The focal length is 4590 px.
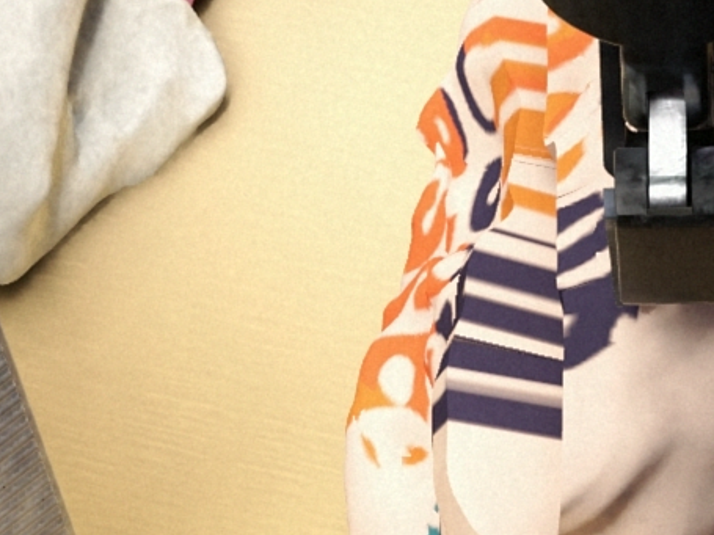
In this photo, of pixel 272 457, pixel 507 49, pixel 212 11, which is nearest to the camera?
pixel 507 49

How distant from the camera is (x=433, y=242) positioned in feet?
4.375

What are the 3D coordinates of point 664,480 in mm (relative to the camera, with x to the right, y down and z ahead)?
(81, 56, 1209)

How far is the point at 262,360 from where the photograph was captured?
56.19 inches

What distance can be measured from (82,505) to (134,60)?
5.94 inches

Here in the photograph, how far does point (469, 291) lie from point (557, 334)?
2.7cm

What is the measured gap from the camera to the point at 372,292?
56.45 inches

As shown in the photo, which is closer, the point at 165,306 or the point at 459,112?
the point at 459,112

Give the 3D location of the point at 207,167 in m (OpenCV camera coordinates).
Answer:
(-0.048, -0.032, 1.469)

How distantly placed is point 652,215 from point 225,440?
0.304 m

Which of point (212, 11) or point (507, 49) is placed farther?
point (212, 11)

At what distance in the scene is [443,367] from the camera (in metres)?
1.248

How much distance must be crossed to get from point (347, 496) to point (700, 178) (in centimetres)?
20.8

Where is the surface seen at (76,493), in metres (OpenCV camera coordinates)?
(-0.086, 0.070, 1.412)

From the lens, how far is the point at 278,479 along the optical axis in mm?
1404

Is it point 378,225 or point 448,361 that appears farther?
point 378,225

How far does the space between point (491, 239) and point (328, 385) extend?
0.526 ft

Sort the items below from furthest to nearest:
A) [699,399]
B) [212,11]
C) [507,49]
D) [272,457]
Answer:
[212,11]
[272,457]
[507,49]
[699,399]

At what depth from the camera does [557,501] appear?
123.0cm

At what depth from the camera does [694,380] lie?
1.212 m

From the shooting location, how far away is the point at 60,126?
4.709ft

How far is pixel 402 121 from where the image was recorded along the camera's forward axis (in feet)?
4.811

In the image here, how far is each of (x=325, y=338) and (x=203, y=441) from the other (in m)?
0.051
